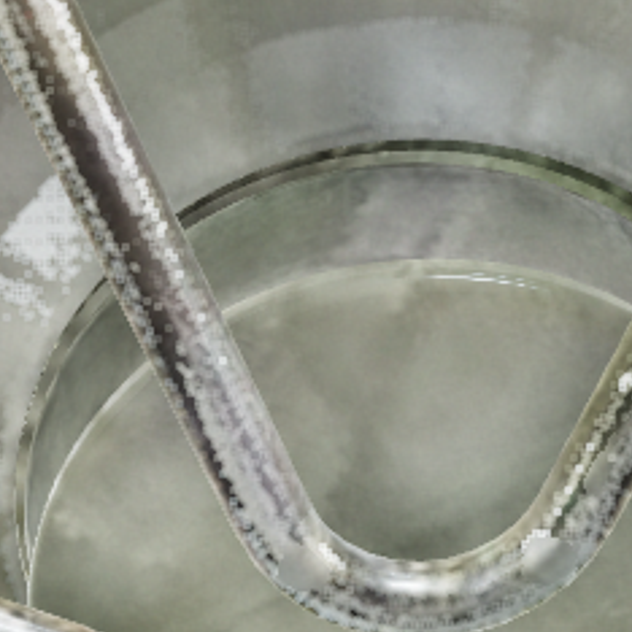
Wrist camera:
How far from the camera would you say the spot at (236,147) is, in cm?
approx. 16.8 centimeters
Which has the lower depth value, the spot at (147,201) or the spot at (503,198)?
the spot at (147,201)
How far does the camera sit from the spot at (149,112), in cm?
approx. 17.1 centimeters
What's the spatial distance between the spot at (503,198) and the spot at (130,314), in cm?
approx. 5.7 centimeters
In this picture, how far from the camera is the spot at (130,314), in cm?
approx. 12.3 centimeters
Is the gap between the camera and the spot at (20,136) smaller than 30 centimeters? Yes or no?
yes
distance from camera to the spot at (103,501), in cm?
approx. 15.8 centimeters
